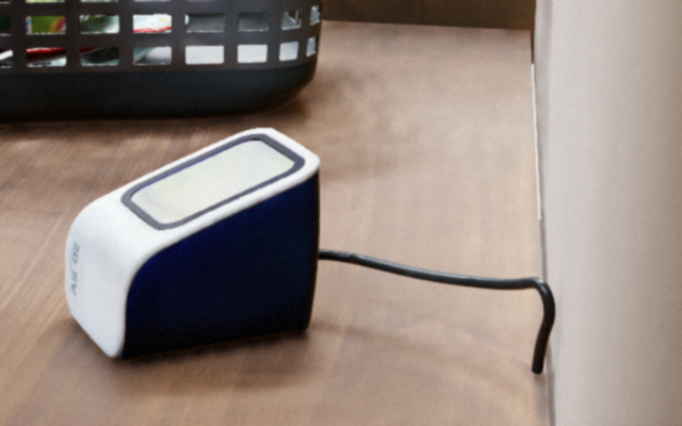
Question: Pick the farther one: the barcode scanner at pixel (133, 252) or the point at (502, 140).
Answer: the point at (502, 140)

Question: Pick the farther one: the point at (204, 27) or the point at (348, 142).
Answer: the point at (204, 27)

Question: Pick the farther one: the point at (51, 61) or the point at (523, 212).
Answer: the point at (51, 61)

Question: Pick the farther one: the point at (145, 224) or the point at (362, 85).
Answer: the point at (362, 85)

